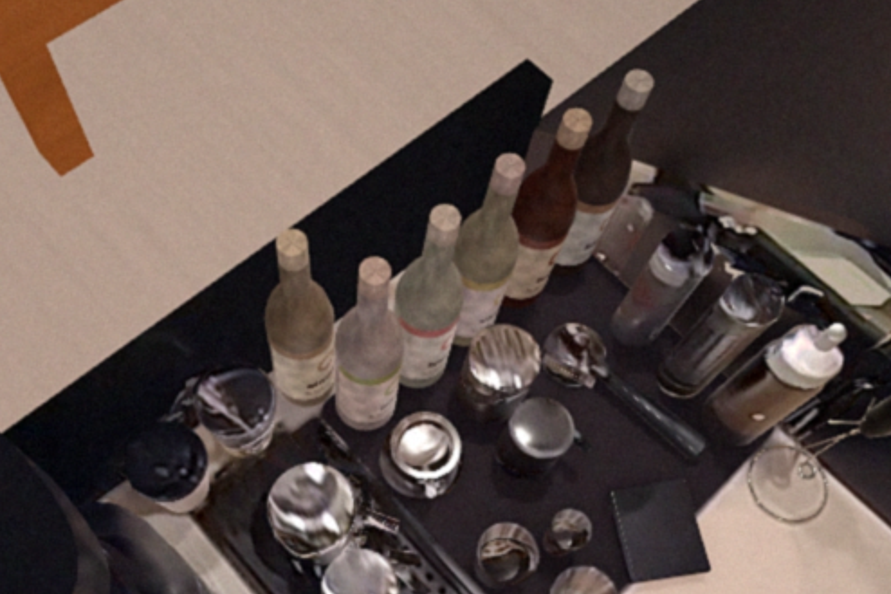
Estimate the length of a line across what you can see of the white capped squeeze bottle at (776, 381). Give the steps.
Physical size ≈ 6.5 cm
Edges: (756, 354), (796, 407)
Size in pixels = √((796 − 756)² + (407 − 354)²) = 66 px
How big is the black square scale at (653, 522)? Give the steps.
Physical size ≈ 10.4 cm
Edges: (645, 483), (670, 579)
Size in pixels = √((670 − 645)² + (579 − 483)²) = 99 px
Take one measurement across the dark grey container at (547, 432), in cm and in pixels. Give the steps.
Physical size ≈ 7.1 cm
Edges: (515, 410), (552, 465)
Size in pixels = √((552 − 515)² + (465 − 410)²) = 66 px
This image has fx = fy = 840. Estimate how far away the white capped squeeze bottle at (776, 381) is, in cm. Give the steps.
Distance from the camera = focal length × physical size ÷ size in pixels = 840 × 6.5 ÷ 66 = 82.7 cm
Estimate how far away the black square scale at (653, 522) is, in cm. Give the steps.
Distance from the camera = focal length × physical size ÷ size in pixels = 840 × 10.4 ÷ 99 = 88.2 cm
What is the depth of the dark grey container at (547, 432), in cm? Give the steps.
Distance from the camera = focal length × physical size ÷ size in pixels = 840 × 7.1 ÷ 66 = 90.4 cm
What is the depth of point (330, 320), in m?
0.813
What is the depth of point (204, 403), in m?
0.831
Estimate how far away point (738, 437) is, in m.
0.929
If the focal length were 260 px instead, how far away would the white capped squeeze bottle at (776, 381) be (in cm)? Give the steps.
Distance from the camera = focal length × physical size ÷ size in pixels = 260 × 6.5 ÷ 66 = 25.6 cm
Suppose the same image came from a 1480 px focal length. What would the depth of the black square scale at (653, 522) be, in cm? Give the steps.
Distance from the camera = focal length × physical size ÷ size in pixels = 1480 × 10.4 ÷ 99 = 155.5 cm
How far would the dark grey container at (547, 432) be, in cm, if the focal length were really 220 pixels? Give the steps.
Distance from the camera = focal length × physical size ÷ size in pixels = 220 × 7.1 ÷ 66 = 23.7 cm
